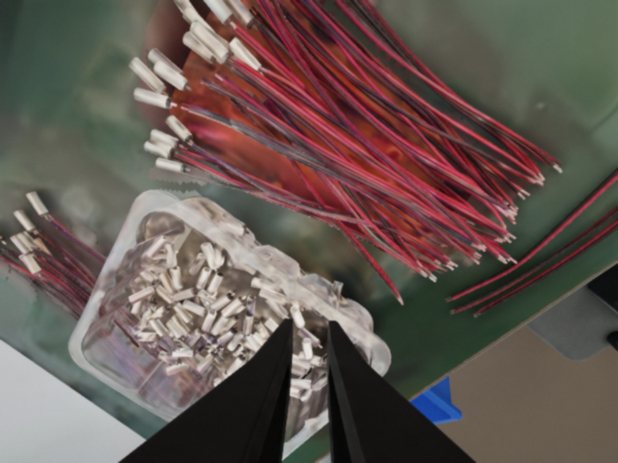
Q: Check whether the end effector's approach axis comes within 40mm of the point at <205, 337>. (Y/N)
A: N
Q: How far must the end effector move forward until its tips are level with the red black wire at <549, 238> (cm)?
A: around 4.6cm
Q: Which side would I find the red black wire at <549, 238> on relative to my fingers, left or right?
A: right
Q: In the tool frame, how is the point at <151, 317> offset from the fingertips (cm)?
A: left by 9.5cm / down by 4.0cm / forward by 5.6cm
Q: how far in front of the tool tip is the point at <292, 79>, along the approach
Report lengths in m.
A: around 0.050m
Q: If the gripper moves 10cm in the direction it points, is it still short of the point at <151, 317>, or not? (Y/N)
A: N
